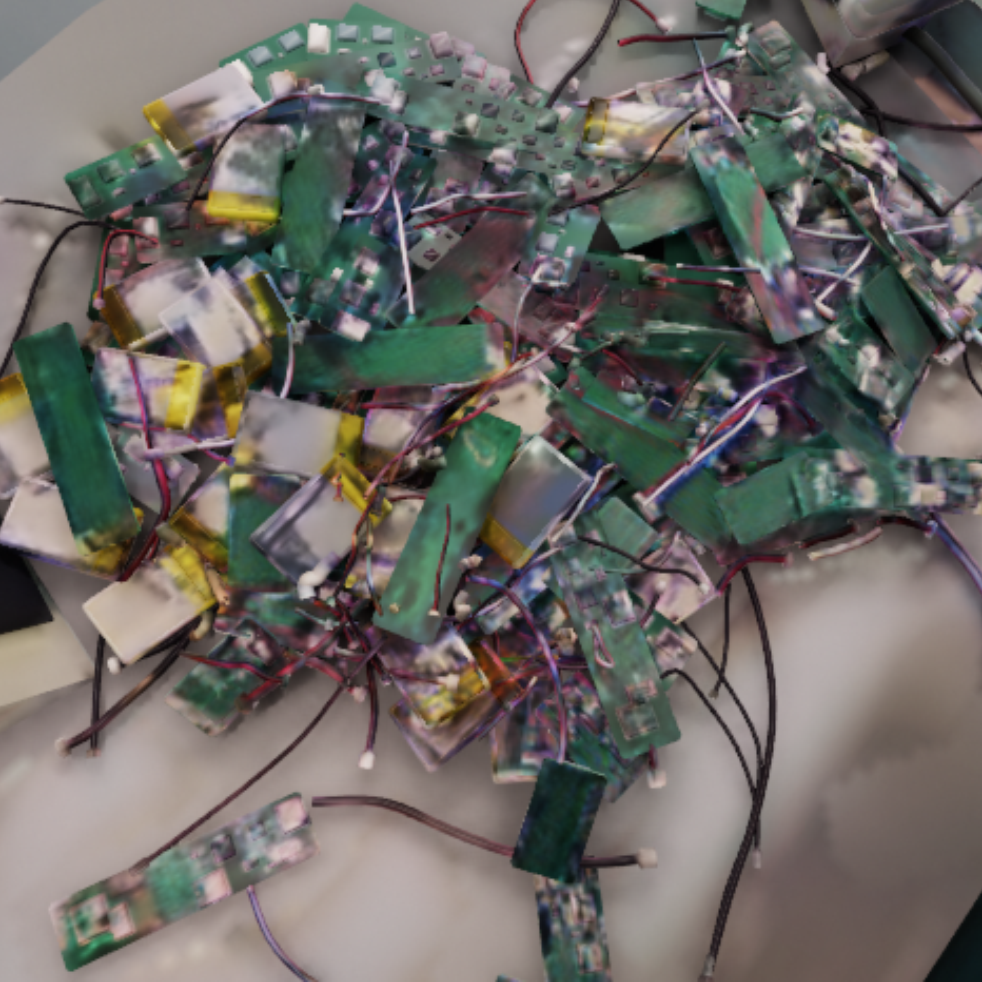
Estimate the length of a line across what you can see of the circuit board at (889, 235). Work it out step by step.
Physical span ~ 6.7 cm
Edge pixels: (836, 169), (964, 328)
Apparent span = sqrt((964 - 836)**2 + (328 - 169)**2) = 204 px
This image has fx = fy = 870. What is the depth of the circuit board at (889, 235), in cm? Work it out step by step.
Distance = focal length * physical span / apparent span = 870 * 6.7 / 204 = 28.6 cm
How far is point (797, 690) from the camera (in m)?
0.26
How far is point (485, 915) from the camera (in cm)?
23.2
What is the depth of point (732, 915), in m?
0.24
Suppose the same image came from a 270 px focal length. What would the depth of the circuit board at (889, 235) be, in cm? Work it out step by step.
Distance = focal length * physical span / apparent span = 270 * 6.7 / 204 = 8.9 cm
